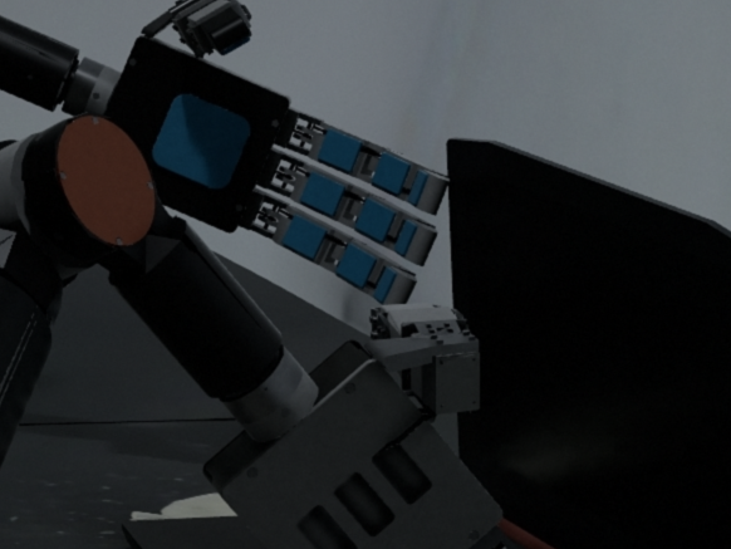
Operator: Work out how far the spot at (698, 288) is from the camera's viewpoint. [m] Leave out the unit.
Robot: 1.79
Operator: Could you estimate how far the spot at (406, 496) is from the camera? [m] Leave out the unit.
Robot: 1.55
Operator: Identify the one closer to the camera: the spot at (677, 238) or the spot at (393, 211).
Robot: spot at (677, 238)
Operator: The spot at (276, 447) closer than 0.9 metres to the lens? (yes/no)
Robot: no
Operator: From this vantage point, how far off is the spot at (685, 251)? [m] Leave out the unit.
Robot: 1.80
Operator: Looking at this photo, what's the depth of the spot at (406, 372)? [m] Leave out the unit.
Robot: 1.56
